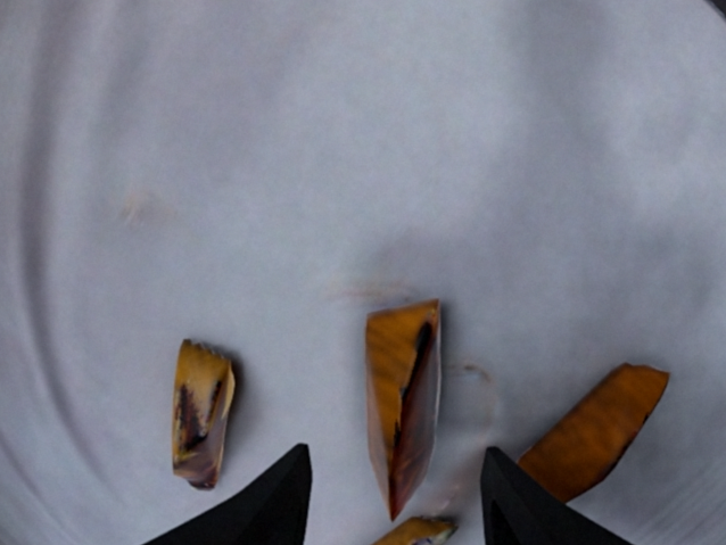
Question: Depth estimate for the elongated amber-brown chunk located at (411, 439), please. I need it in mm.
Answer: 125

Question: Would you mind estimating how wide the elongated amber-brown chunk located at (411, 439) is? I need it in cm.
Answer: 2.6

